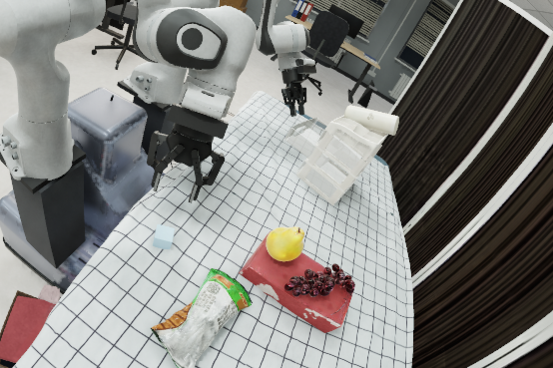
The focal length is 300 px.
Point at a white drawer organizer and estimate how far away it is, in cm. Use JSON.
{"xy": [325, 165], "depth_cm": 108.3}
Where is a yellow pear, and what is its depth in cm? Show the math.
Position in the image: (283, 239)
Edges: (266, 243), (303, 243)
Apparent size = 303 − 266 = 37 px
Actual size ≈ 7.2 cm
Distance = focal length × actual size / apparent size = 300 × 7.2 / 37 = 58.4 cm
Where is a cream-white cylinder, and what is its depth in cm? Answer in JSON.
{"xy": [369, 120], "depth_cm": 90.0}
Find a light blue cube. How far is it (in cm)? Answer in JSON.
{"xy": [167, 235], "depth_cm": 54.5}
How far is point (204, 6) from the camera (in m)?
0.77
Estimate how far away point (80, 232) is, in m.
0.75
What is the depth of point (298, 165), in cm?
101.9
